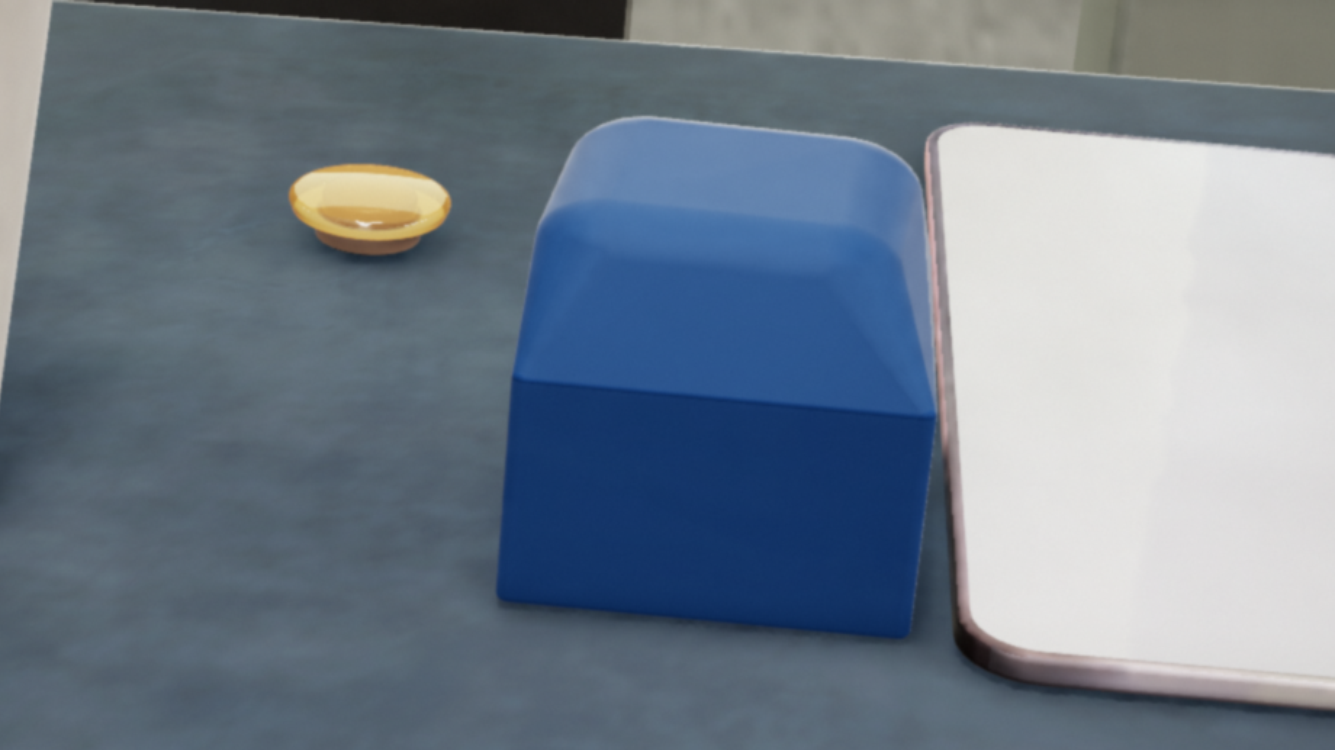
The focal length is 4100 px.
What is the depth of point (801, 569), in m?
0.62
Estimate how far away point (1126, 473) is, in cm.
66.9
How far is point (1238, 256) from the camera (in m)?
0.76
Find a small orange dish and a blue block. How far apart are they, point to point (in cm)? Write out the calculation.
Small orange dish: pixel (392, 203), depth ≈ 73.8 cm
Blue block: pixel (685, 264), depth ≈ 60.8 cm
Gap across the image ≈ 5.3 cm
Depth gap = 73.8 − 60.8 = 13.0 cm
Total distance = √(gap across the image² + depth gap²) = √(5.3² + 13.0²) = 14.0 cm
